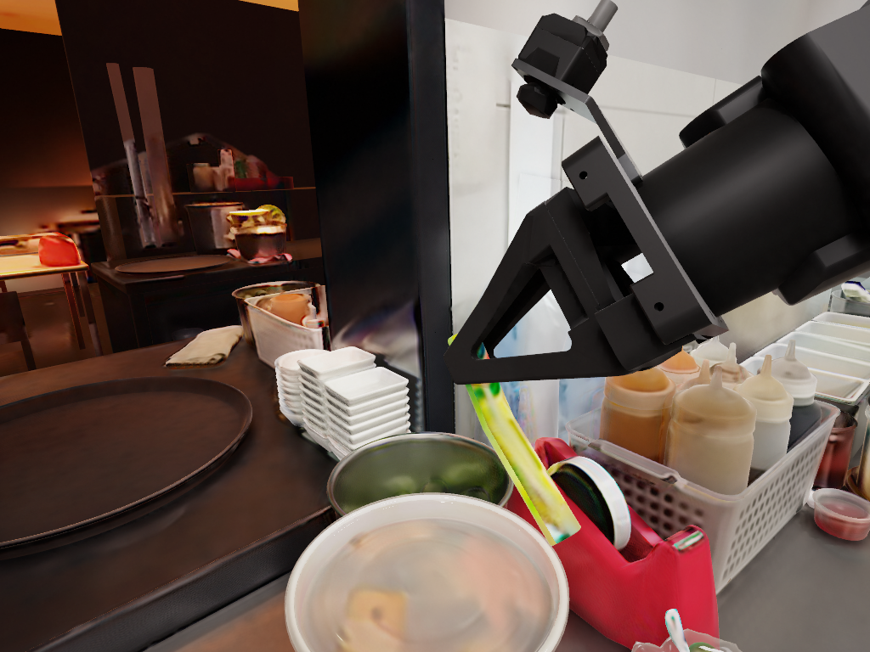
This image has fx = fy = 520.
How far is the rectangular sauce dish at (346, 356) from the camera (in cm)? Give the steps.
Real span ≈ 8.1 cm
Opposite edges: (303, 371), (370, 354)
Apparent span = √((370 - 303)² + (371 - 354)²) = 69 px
Distance = focal length × real span / apparent span = 520 × 8.1 / 69 = 61.0 cm
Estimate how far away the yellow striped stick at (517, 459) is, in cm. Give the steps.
Real span ≈ 1.4 cm
Opposite edges: (505, 467), (535, 450)
Apparent span = √((535 - 505)² + (467 - 450)²) = 34 px
Distance = focal length × real span / apparent span = 520 × 1.4 / 34 = 21.4 cm
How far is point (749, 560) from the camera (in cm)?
48.2
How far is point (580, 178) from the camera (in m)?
0.16
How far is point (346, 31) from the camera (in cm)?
54.1
